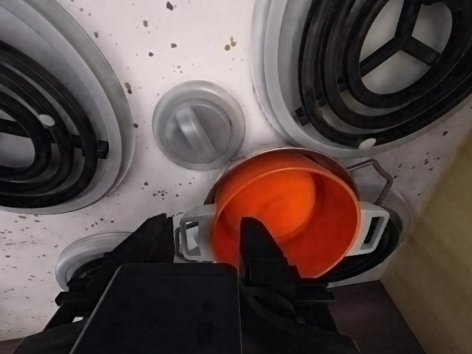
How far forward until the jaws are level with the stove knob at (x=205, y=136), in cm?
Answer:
2.2 centimetres
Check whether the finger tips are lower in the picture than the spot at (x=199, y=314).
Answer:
No
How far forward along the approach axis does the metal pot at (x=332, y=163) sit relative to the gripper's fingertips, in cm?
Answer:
1.8 centimetres
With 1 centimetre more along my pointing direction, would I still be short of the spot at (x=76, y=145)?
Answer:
Yes
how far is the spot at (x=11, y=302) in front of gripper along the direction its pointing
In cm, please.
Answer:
6.1 centimetres
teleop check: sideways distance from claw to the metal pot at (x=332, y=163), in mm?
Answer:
Right by 70 millimetres
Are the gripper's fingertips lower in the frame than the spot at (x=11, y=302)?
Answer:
No
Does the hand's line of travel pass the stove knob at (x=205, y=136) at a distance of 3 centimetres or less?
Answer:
No
